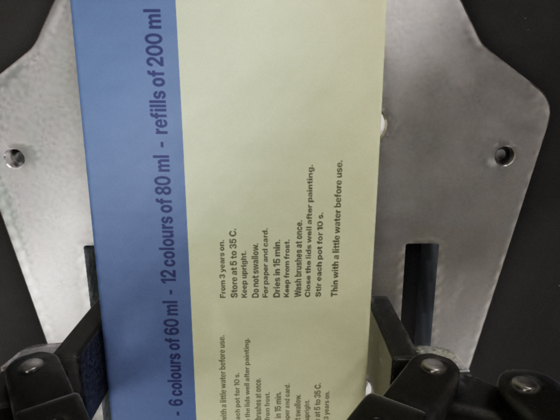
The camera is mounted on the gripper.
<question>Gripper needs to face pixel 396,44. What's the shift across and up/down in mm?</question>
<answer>right by 47 millimetres; up by 86 millimetres</answer>
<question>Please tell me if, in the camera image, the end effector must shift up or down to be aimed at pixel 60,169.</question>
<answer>up</answer>
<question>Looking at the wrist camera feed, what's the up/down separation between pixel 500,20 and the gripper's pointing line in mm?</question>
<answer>up by 95 millimetres</answer>
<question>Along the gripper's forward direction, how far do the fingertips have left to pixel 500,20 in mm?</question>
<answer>~31 millimetres</answer>
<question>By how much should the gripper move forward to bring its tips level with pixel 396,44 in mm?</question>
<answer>~10 millimetres</answer>
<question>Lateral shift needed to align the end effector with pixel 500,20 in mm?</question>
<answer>right by 88 millimetres</answer>
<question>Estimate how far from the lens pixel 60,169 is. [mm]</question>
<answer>~162 millimetres</answer>
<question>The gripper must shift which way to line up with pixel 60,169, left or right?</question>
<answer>left</answer>
